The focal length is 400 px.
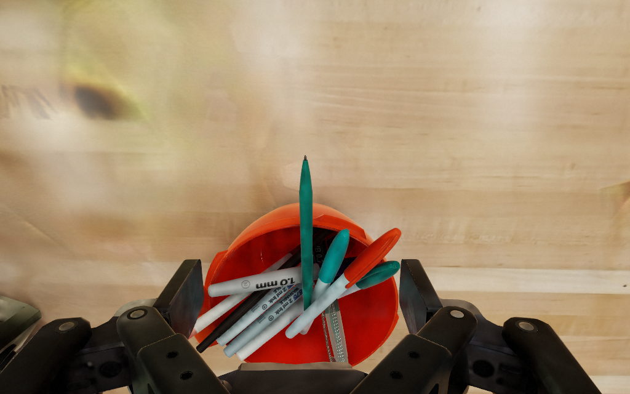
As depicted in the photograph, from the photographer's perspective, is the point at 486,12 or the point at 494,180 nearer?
the point at 486,12

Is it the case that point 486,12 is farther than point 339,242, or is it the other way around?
point 486,12

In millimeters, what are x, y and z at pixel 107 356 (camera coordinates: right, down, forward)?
(-60, 47, 116)

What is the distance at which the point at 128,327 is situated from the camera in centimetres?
11.5

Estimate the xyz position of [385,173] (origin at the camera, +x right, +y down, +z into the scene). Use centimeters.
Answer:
(5.9, -2.0, 33.6)

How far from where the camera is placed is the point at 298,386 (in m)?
0.098

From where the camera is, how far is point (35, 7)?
0.286 meters

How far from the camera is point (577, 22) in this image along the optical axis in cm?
29.2

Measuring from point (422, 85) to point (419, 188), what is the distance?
8.6cm

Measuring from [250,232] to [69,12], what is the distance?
0.207 meters

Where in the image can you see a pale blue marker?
(285, 302)

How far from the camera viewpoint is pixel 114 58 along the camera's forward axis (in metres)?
0.300

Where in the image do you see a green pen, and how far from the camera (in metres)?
(309, 282), 0.288 metres

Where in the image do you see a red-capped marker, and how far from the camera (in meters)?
[322, 301], 0.291 meters

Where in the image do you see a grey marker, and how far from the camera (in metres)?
[280, 281], 0.289 metres

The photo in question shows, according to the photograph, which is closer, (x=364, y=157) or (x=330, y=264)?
(x=330, y=264)

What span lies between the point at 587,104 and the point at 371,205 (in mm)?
187

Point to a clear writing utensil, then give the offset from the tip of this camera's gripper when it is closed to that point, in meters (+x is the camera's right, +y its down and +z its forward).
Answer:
[334,333], offset (0.021, 0.073, 0.126)

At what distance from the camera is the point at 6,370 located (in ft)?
0.323

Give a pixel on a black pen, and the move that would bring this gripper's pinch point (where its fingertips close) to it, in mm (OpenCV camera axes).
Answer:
[256, 297], offset (-39, 43, 117)

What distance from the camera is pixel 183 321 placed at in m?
0.143

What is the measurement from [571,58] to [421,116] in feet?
0.385

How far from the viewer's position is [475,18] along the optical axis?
0.952 feet
